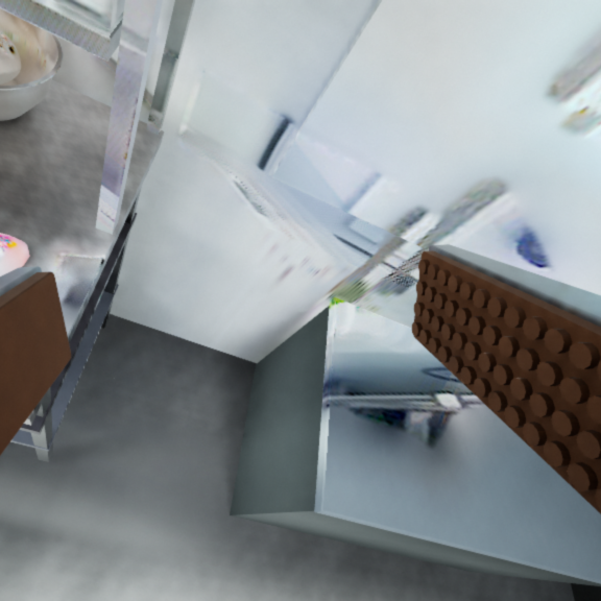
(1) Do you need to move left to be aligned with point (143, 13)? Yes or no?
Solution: yes
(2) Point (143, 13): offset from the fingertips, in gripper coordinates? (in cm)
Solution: left by 7.3 centimetres / up by 15.4 centimetres / forward by 35.5 centimetres
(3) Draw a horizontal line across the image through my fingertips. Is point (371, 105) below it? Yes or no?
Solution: no
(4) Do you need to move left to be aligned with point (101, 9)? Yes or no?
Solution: yes
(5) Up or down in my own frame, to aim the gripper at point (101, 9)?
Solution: up
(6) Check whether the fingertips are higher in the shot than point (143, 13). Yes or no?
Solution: no
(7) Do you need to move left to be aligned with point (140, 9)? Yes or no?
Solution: yes
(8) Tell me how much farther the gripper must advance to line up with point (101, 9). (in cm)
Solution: approximately 36.9 centimetres
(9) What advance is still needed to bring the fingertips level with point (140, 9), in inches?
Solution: approximately 13.9 inches
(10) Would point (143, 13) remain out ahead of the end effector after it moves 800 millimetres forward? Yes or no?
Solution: no
